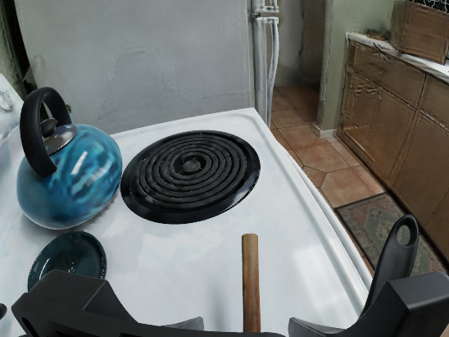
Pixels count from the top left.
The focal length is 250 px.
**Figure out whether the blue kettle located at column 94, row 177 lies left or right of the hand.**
left

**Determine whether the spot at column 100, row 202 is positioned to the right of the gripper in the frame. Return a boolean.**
false

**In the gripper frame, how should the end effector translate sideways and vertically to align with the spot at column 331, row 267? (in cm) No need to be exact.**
10 to the right / 5 down

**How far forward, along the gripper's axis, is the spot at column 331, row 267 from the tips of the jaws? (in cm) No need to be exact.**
12

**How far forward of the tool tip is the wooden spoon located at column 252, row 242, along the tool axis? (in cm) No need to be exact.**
7

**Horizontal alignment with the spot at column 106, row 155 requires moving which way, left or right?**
left

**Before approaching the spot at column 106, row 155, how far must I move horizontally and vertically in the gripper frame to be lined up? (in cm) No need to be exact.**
21 to the left / 6 up

